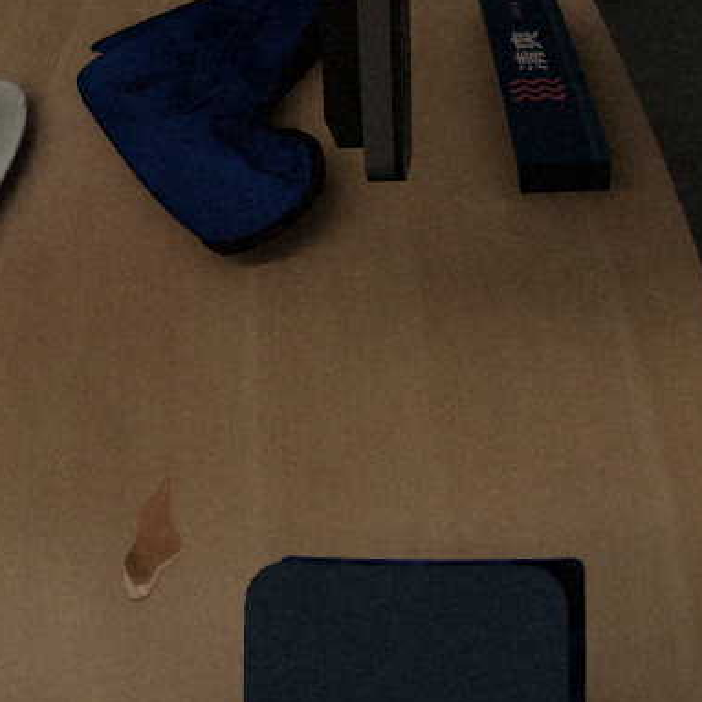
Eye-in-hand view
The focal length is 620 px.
> Can you measure the dark blue box at <519, 28> to the blue square block at <435, 657> (centimeters)?
37.0
> I want to know how far the blue square block at <435, 657> is from the camera. In centimeters, please.
9.8
> Could you figure out which of point <41, 19> and the dark blue box at <519, 28> is farther away?
point <41, 19>
> Where along the depth axis is point <10, 288>, counting from the camera (centimeters)?
36.2
> Depth of point <341, 2> from the viewer (centimeters)?
9.1
> the depth at point <110, 338> (centimeters)?
33.3
> Work out how far point <449, 281> is from the camera's viewpoint. In centimeters, please.
31.4
